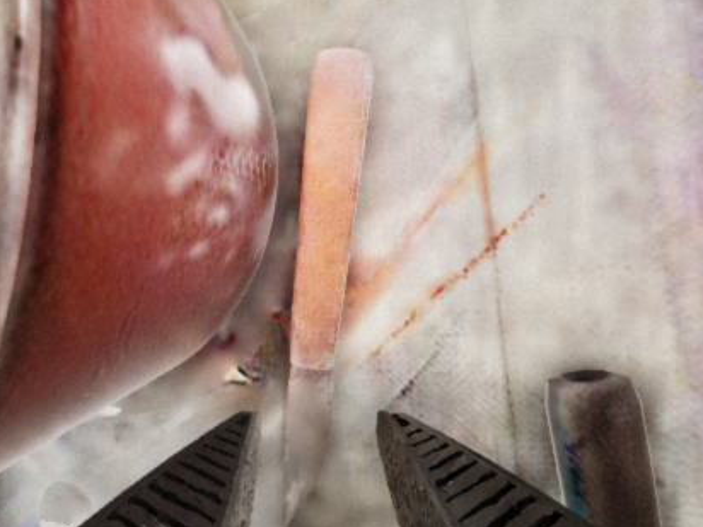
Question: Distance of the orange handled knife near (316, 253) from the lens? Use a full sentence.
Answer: Along the camera's viewing axis, the orange handled knife near (316, 253) is 11.0 cm out.

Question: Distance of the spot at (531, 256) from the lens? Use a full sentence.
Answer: Along the camera's viewing axis, the spot at (531, 256) is 11.3 cm out.

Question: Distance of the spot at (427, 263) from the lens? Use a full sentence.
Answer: Along the camera's viewing axis, the spot at (427, 263) is 11.8 cm out.

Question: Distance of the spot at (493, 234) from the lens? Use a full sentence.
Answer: Along the camera's viewing axis, the spot at (493, 234) is 11.5 cm out.

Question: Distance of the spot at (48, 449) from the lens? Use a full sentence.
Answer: Along the camera's viewing axis, the spot at (48, 449) is 14.7 cm out.

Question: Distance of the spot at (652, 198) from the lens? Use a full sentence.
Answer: Along the camera's viewing axis, the spot at (652, 198) is 10.6 cm out.

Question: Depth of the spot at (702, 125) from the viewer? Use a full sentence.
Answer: The camera sees the spot at (702, 125) at a depth of 9.9 cm.

